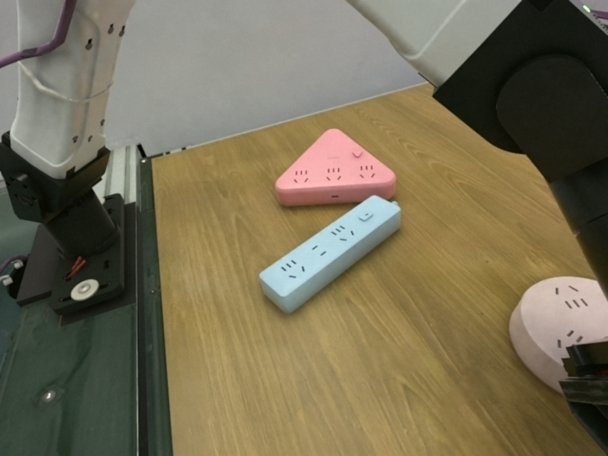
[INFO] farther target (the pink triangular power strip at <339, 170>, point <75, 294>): the pink triangular power strip at <339, 170>
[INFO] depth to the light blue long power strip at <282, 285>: 35.2 centimeters
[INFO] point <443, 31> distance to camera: 15.7 centimeters
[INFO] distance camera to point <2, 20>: 52.8 centimeters
